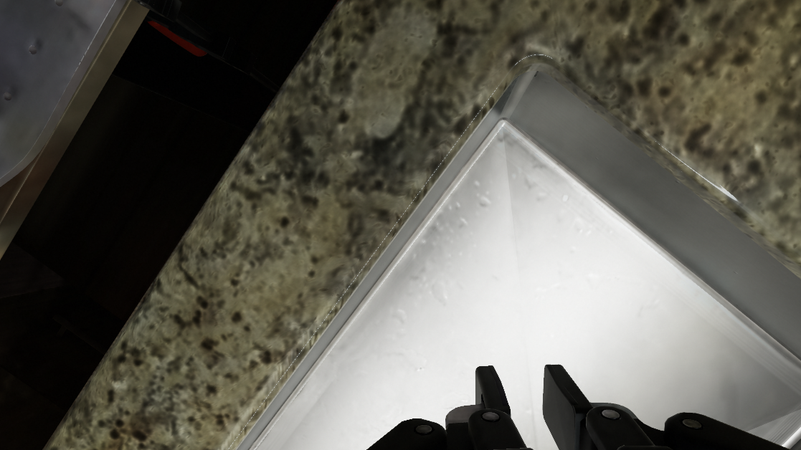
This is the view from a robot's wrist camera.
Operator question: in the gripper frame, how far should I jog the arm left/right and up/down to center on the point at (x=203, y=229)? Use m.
Left: 0.152 metres, up: 0.052 metres.
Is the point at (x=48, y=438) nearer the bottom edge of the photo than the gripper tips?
Yes.
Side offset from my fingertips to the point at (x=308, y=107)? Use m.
Left: 0.093 metres.
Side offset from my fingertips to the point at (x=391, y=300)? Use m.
Left: 0.065 metres.
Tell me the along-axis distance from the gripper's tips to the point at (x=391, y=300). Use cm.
Approx. 23.0 centimetres.
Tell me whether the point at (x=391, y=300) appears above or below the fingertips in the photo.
Above.
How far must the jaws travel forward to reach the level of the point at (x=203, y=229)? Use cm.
Approx. 8.1 centimetres.
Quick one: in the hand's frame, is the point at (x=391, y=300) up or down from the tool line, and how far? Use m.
Down: 0.022 metres.
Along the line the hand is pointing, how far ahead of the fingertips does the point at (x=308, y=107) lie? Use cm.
Approx. 8.1 centimetres.
